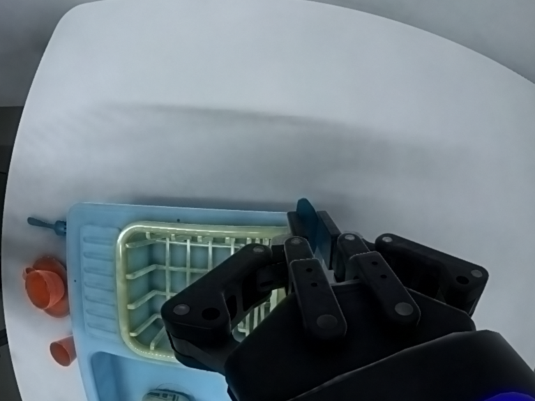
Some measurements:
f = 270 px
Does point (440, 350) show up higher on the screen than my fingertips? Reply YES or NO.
NO.
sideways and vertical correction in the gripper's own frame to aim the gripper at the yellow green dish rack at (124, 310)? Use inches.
left: 6.2, then down: 4.2
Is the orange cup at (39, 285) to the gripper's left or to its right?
left
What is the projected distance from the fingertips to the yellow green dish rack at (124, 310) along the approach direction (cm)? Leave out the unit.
2.1
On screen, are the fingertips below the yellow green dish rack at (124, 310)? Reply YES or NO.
NO.
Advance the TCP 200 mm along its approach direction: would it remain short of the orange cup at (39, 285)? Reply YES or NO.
NO.
